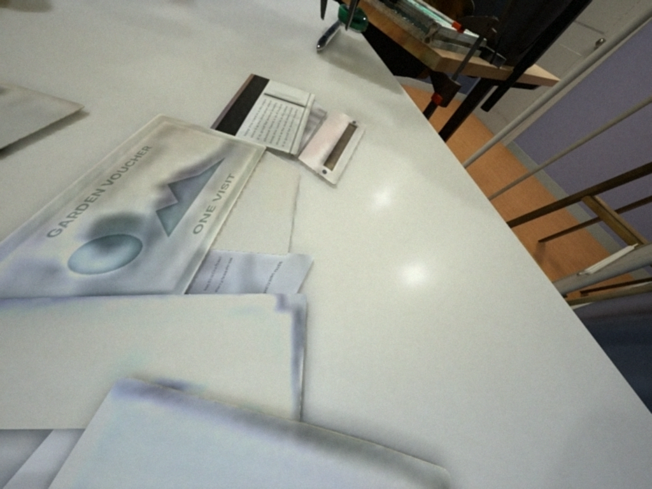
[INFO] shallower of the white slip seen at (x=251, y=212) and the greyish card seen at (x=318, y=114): white slip
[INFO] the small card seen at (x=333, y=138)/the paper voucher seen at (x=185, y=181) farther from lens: small card
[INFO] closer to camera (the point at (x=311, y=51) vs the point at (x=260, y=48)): point at (x=260, y=48)
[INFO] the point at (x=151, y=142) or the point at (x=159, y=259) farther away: point at (x=151, y=142)
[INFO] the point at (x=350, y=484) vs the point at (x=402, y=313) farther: point at (x=402, y=313)
